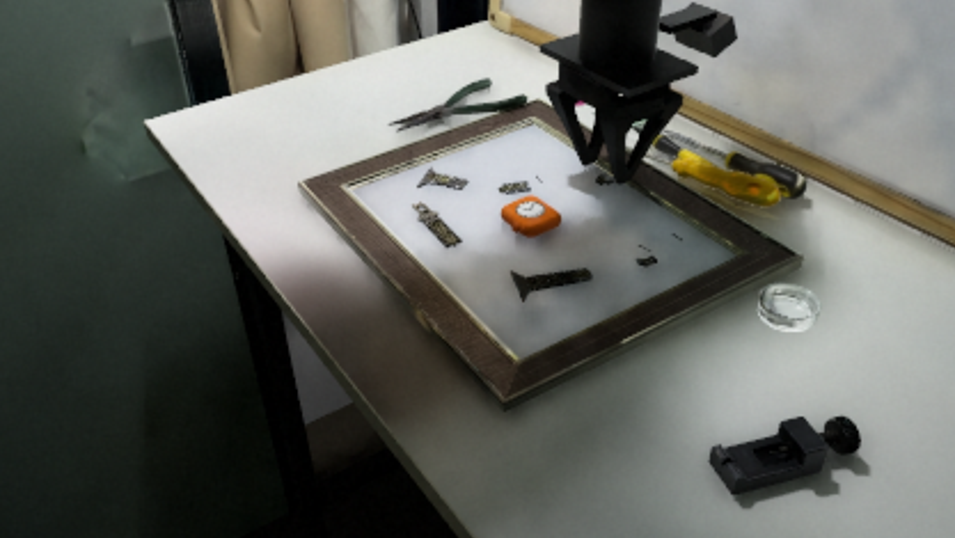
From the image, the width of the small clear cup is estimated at 4.2 centimetres.
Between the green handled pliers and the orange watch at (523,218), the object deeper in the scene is the green handled pliers.
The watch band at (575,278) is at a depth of 59.3 centimetres.
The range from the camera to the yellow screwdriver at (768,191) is 64.3 centimetres.
